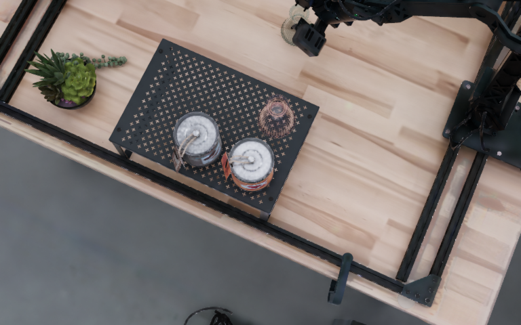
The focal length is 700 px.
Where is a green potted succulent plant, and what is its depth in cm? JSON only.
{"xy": [65, 89], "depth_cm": 135.5}
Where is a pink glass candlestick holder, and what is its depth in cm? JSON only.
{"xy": [275, 120], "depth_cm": 121.6}
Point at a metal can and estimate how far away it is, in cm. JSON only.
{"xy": [264, 181], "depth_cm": 117.6}
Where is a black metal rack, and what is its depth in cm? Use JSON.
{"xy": [293, 143], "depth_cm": 125.7}
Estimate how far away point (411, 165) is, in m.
1.388
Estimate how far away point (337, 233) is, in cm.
135.8
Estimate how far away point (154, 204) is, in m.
2.198
